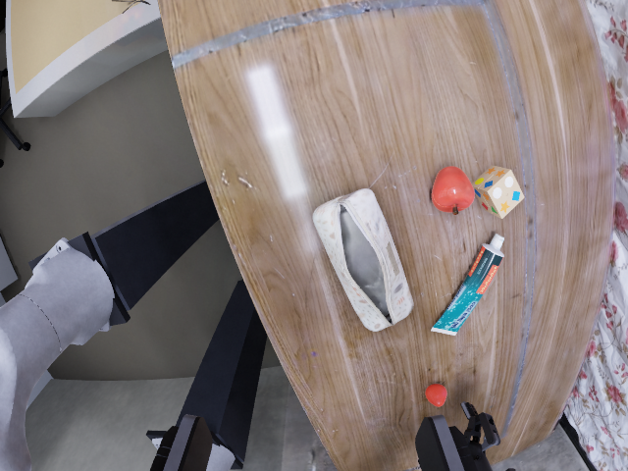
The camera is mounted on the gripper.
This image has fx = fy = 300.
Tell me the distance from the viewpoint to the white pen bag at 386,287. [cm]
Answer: 38.5
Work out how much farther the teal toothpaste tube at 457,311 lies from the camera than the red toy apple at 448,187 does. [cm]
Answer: 9.2
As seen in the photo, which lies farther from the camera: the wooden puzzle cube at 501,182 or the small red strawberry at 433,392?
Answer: small red strawberry
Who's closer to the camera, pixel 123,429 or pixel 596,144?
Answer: pixel 596,144
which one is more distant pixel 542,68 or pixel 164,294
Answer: pixel 164,294
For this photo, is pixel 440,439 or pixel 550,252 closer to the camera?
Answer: pixel 440,439
